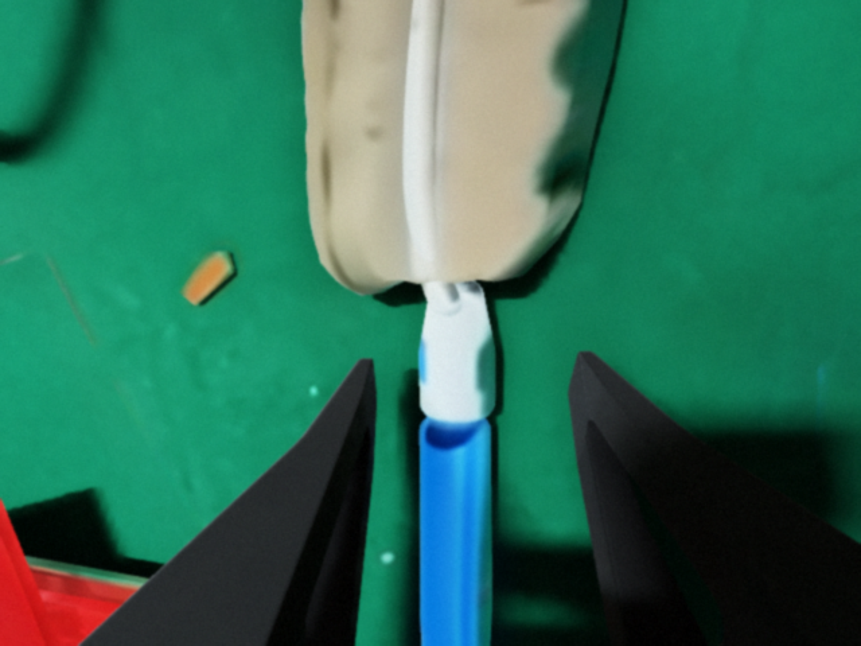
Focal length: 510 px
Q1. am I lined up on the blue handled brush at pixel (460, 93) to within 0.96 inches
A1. no

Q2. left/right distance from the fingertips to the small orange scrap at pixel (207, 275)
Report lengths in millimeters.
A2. left: 69 millimeters

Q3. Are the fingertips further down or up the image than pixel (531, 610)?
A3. up

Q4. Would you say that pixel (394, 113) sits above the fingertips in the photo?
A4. yes

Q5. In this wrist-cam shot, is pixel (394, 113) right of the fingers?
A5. no

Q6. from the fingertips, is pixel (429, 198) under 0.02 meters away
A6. no

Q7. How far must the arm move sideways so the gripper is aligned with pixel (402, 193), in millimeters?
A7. left: 16 millimeters

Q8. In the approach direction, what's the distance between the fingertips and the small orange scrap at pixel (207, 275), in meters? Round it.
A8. about 0.03 meters

